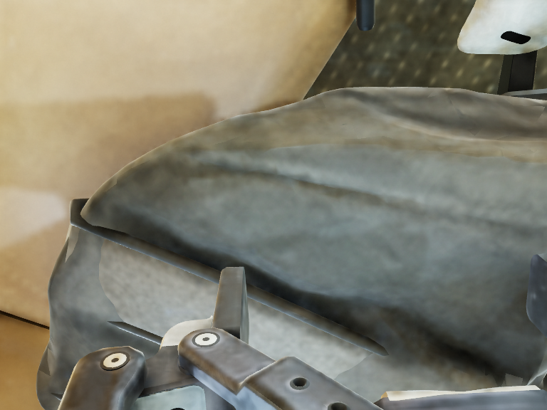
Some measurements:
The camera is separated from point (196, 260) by 25.6 cm.
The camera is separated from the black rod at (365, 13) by 29.1 cm.
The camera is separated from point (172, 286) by 25.7 cm.
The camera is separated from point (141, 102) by 30.0 cm.
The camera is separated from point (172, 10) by 27.3 cm.
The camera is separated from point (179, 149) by 23.6 cm.
